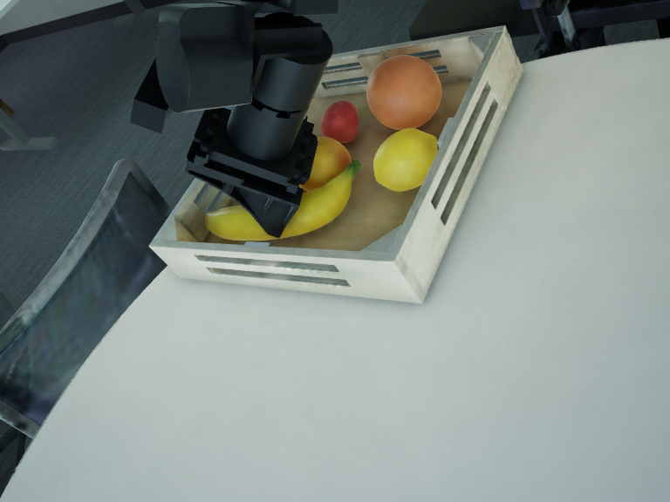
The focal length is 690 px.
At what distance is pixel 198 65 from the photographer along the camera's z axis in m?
0.45

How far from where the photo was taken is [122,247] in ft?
3.58

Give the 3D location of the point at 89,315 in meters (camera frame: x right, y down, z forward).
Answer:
(-0.372, 0.099, 1.046)

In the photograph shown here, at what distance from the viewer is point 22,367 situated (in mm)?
980

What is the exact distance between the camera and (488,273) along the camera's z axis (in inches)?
21.22

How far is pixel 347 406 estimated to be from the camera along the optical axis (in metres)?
0.52

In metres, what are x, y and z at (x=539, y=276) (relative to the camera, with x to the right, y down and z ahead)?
(0.152, 0.019, 0.513)

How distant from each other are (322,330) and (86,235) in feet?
1.83

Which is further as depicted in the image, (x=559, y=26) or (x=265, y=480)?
(x=559, y=26)

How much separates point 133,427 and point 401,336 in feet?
0.87

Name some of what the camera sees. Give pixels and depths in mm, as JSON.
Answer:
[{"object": "small red fruit", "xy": [344, 117], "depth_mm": 705}, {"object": "yellow banana", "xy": [231, 220], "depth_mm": 674}, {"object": "yellow lemon", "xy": [399, 169], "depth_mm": 606}, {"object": "orange", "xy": [403, 77], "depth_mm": 647}]

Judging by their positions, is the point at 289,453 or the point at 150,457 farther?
the point at 150,457

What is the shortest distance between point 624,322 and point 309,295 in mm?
271

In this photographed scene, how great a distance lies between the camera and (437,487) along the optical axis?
44.6 cm

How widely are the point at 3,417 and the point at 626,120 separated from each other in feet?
2.93

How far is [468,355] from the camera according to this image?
49.9 cm

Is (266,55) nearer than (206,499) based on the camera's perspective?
Yes

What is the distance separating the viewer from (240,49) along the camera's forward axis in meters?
0.47
